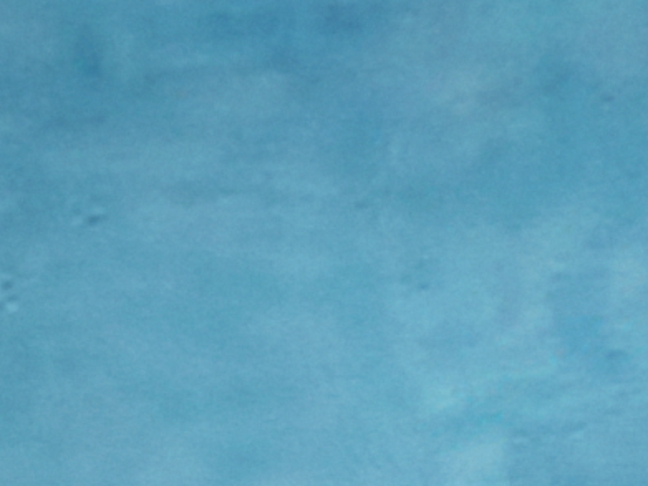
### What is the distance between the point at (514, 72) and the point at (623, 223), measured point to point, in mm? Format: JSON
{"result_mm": 37}

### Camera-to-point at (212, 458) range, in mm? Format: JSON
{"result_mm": 289}

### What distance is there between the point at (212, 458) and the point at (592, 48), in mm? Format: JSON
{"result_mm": 118}

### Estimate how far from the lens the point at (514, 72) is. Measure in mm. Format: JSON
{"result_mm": 233}

